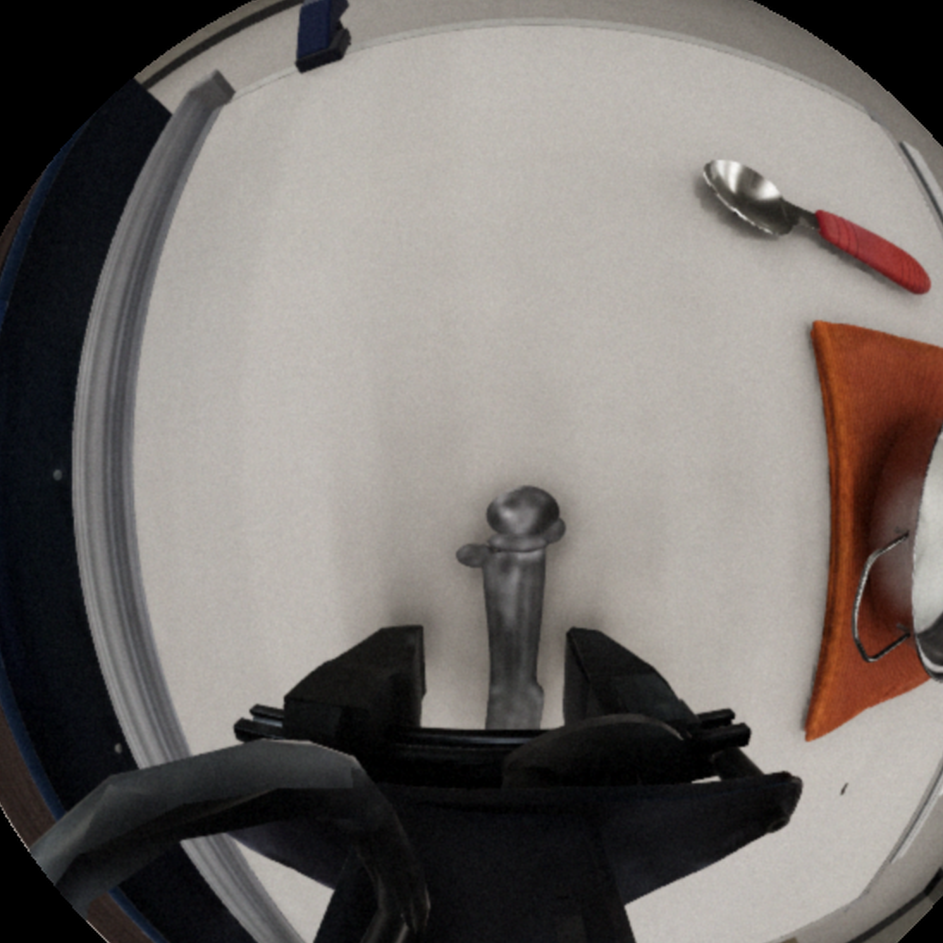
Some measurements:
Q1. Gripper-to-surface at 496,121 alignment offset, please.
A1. Right: 0.0 cm, up: 19.7 cm

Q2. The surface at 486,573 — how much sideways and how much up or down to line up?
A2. Left: 0.2 cm, up: 2.4 cm

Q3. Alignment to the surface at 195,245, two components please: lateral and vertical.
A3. Left: 13.7 cm, up: 16.3 cm

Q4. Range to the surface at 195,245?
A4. 11.1 cm

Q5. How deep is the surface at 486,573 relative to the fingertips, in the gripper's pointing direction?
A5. 0.6 cm

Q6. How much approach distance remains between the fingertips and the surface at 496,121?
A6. 1.2 cm

